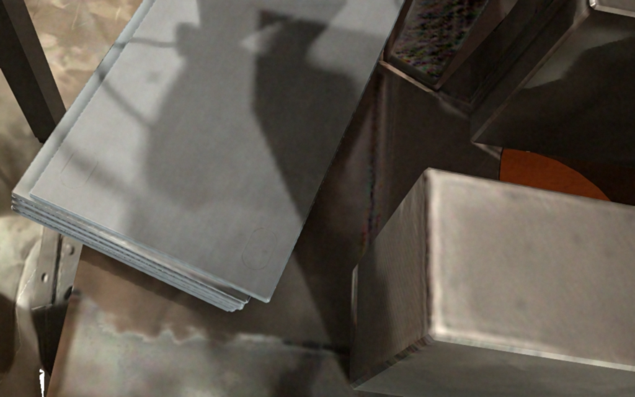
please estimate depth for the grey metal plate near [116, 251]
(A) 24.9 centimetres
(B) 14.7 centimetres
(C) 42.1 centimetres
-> (A) 24.9 centimetres
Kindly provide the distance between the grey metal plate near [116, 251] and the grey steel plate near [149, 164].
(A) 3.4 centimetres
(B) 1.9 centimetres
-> (A) 3.4 centimetres
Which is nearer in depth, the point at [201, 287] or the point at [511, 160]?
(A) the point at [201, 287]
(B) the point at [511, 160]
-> (A) the point at [201, 287]
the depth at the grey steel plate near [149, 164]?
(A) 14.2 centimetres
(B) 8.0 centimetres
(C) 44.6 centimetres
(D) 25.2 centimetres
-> (D) 25.2 centimetres
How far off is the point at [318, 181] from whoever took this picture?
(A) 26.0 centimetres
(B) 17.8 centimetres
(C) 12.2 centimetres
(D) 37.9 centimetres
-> (A) 26.0 centimetres
